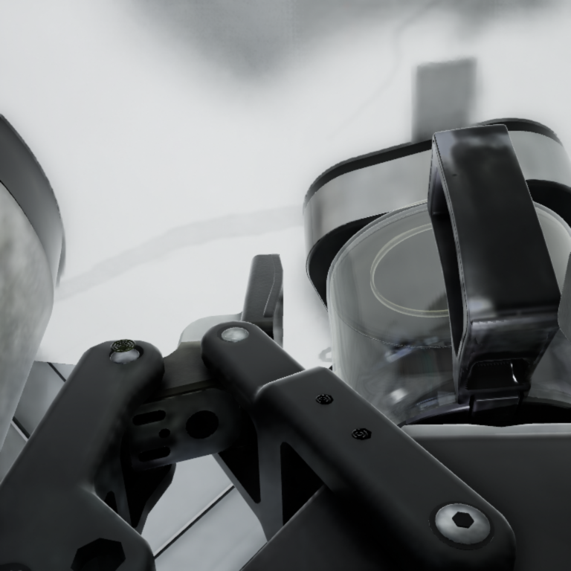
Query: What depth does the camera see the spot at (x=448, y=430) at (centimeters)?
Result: It's 9.9 cm away.
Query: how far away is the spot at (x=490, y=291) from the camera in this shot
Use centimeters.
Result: The depth is 20.9 cm.
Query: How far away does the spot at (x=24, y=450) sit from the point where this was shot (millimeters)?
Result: It's roughly 91 mm from the lens.
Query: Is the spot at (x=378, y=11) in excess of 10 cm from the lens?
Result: Yes
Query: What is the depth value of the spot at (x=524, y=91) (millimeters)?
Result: That's 313 mm.
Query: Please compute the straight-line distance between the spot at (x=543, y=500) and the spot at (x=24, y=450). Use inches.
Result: Straight line: 2.7 in.
